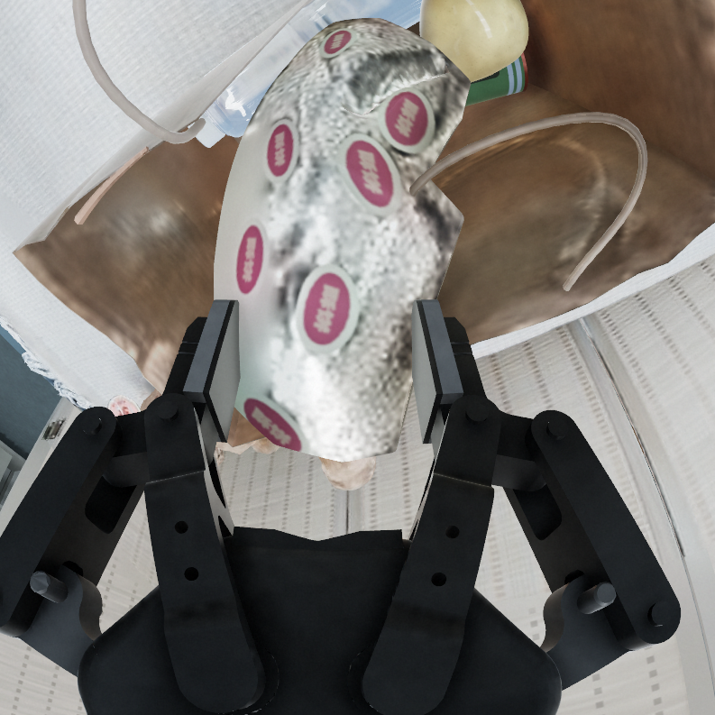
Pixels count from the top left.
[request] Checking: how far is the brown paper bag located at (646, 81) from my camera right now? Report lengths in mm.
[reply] Its depth is about 137 mm.
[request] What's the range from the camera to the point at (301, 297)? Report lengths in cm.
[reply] I'd estimate 11.7 cm.
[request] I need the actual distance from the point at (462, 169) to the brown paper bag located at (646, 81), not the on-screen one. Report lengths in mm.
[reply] About 142 mm, straight-line.
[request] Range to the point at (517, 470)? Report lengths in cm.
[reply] 9.3 cm or so.
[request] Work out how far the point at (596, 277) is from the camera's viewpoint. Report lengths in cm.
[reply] That's 14.9 cm.
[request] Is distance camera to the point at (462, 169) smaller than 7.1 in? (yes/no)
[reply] No
